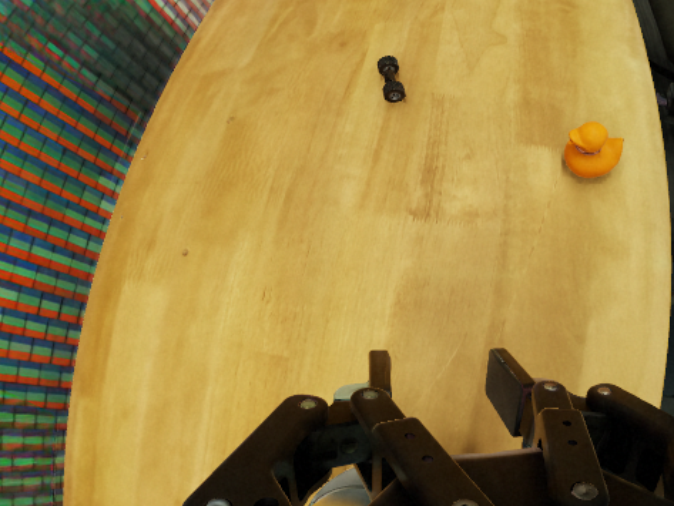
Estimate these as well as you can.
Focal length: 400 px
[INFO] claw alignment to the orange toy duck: 15.0cm right, then 10.8cm up
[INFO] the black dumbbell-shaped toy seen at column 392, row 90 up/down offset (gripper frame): 17.0cm up
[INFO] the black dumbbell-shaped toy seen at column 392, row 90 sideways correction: 0.3cm left
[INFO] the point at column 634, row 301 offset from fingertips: 17.6cm right, then 0.1cm up, then 9.6cm forward
